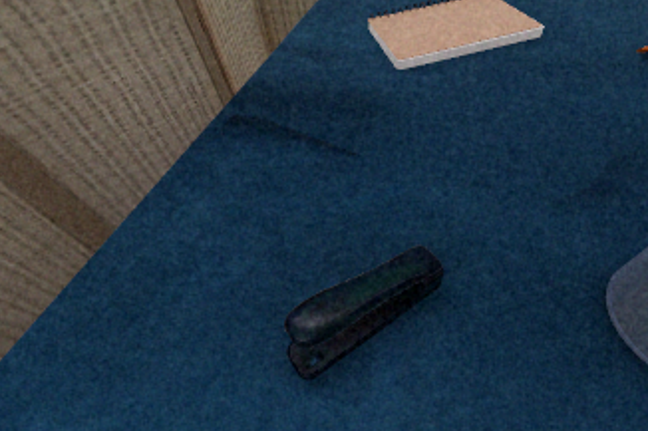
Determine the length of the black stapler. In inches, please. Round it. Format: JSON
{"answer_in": 5}

